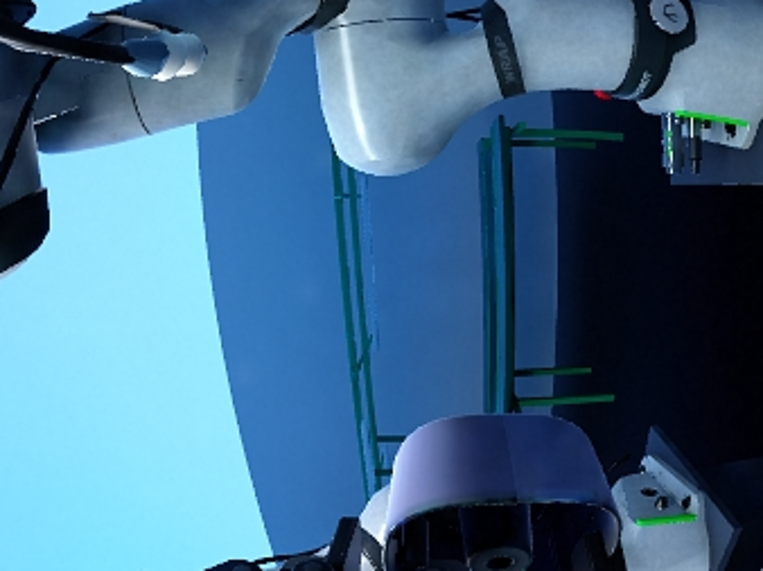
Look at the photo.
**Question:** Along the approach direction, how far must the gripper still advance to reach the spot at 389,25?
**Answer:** 0.121 m from the fingertips.

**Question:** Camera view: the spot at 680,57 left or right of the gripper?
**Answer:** right

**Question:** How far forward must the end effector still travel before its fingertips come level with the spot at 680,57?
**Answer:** Still 0.119 m.

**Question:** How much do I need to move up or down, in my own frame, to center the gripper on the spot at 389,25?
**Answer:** 0.292 m up.

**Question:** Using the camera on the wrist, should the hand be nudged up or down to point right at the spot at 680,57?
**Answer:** Should be up.

